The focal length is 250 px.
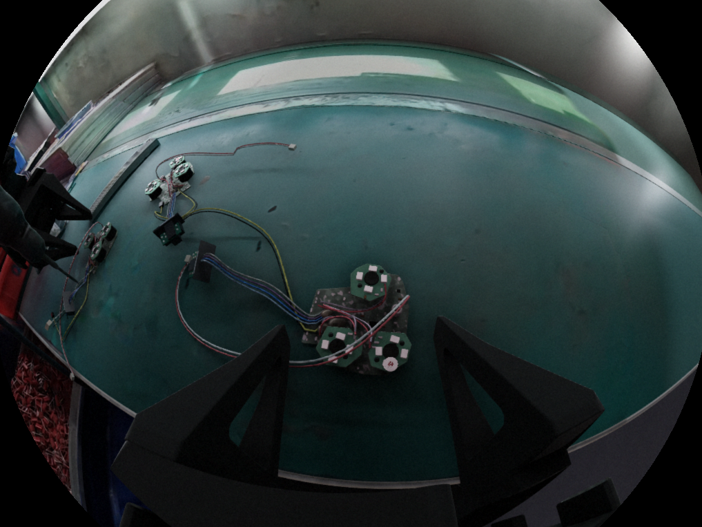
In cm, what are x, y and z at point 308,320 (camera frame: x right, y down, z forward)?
(-2.2, 3.0, 12.7)

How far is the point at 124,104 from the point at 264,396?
0.798m

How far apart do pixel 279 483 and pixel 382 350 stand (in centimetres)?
63.1

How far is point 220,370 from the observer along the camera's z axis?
0.209 ft

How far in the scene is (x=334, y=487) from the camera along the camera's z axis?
42.9 cm

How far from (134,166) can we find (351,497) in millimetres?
378

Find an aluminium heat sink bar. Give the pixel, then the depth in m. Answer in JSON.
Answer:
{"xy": [150, 146], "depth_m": 0.230}

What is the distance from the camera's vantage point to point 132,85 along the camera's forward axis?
1.207 feet

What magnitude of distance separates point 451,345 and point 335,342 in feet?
0.173

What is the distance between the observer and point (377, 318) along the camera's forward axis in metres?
0.127

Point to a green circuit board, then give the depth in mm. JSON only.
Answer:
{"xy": [362, 304], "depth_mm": 131}

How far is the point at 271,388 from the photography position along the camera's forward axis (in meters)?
0.090

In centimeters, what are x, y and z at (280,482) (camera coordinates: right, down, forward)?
(-17.5, 54.4, 43.4)

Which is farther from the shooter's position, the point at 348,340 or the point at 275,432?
the point at 348,340

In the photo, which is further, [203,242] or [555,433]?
[203,242]

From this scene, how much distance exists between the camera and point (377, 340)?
11.2 cm

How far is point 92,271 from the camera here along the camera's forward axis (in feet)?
0.499

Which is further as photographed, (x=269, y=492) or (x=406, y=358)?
(x=406, y=358)

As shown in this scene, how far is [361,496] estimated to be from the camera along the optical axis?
0.027m
